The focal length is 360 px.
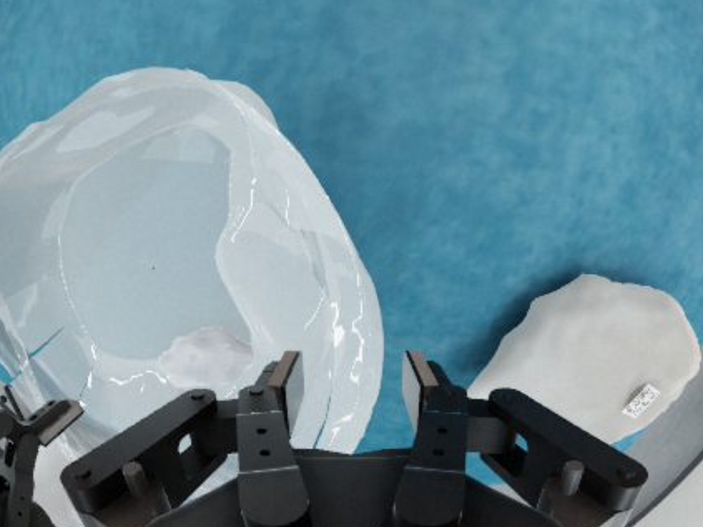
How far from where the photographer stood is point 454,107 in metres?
0.217

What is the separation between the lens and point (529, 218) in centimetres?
24.9

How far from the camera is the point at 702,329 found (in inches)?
11.93

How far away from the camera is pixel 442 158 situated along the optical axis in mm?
233

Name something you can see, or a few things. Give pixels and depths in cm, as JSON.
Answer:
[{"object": "crumpled wad", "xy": [193, 358], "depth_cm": 26.4}]

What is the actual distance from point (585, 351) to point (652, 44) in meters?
0.260

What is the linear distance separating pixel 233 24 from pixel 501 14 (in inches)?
7.19

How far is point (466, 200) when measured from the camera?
0.245m

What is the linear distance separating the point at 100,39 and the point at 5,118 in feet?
0.481

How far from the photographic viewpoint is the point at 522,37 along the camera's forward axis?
0.192 metres

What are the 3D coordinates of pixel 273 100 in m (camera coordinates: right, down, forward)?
(-0.053, -0.108, 0.218)

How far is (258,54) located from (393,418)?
0.344m

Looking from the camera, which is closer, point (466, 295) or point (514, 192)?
point (514, 192)

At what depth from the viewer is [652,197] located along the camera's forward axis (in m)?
0.236

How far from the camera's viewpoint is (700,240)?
0.823 ft

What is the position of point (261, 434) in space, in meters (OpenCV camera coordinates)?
(-0.021, 0.040, 0.075)

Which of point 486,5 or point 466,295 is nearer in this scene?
point 486,5
